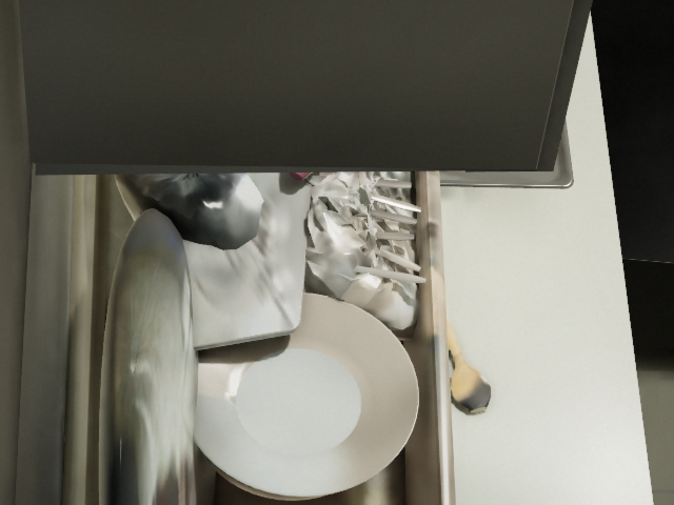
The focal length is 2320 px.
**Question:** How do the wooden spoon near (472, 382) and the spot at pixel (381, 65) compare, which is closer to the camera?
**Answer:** The spot at pixel (381, 65)

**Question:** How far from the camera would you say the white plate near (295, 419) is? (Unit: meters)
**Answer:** ~2.20 meters

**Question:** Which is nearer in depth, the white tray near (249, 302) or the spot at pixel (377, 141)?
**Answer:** The spot at pixel (377, 141)

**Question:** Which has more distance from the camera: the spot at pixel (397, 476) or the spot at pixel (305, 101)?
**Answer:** The spot at pixel (397, 476)

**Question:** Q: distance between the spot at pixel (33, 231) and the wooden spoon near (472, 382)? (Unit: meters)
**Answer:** ~0.79 meters

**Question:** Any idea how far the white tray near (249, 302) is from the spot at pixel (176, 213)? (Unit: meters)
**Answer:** ~0.11 meters

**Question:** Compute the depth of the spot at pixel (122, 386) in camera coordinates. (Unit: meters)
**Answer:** ~2.03 meters

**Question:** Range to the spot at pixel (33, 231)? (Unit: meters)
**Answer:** ~1.62 meters

